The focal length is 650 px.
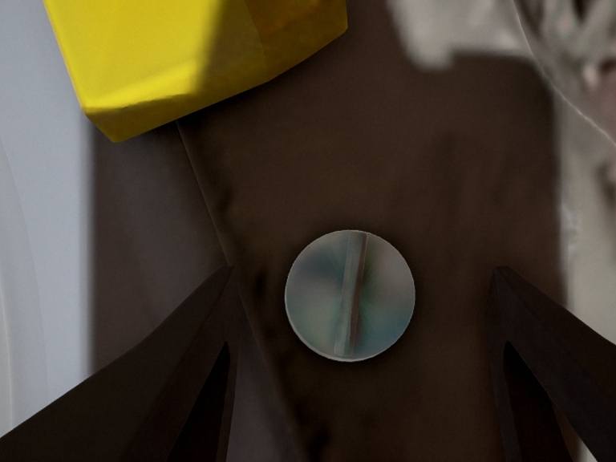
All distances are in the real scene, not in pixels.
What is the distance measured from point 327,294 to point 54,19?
75 millimetres

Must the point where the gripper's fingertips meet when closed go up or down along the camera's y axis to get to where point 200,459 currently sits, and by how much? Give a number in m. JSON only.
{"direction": "down", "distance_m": 0.026}

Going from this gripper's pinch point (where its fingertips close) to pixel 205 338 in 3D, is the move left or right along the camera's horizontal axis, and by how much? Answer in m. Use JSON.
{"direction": "left", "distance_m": 0.026}

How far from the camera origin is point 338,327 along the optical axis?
124 mm

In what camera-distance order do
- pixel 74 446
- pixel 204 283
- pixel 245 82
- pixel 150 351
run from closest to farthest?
1. pixel 74 446
2. pixel 150 351
3. pixel 204 283
4. pixel 245 82

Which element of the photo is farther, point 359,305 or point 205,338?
point 359,305

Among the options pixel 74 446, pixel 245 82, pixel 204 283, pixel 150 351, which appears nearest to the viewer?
pixel 74 446

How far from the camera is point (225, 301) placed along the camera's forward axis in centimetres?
11.2

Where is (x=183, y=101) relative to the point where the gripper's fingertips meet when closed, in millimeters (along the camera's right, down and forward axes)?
(-36, -38, 6)

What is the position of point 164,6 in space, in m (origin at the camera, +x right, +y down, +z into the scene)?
(-0.028, -0.043, 0.125)

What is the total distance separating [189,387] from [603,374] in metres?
0.054

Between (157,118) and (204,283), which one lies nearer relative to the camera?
(204,283)

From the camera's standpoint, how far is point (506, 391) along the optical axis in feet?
0.371

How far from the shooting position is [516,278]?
0.370 feet

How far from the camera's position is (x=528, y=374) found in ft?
0.370

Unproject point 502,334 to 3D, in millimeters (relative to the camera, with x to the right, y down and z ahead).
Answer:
(35, 19, 115)

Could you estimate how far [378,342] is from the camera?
0.126 metres

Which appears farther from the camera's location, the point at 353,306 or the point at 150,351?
the point at 353,306

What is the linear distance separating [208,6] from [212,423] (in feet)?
0.252

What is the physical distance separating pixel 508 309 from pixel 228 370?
51 mm

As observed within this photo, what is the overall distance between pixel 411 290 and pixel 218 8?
0.217 feet

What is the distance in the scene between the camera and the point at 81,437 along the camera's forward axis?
0.069 metres

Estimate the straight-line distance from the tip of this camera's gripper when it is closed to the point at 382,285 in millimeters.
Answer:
4

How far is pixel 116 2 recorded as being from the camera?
0.126 metres

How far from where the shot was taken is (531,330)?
0.326 feet

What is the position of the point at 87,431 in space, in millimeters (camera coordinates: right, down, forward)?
(-23, 21, 70)
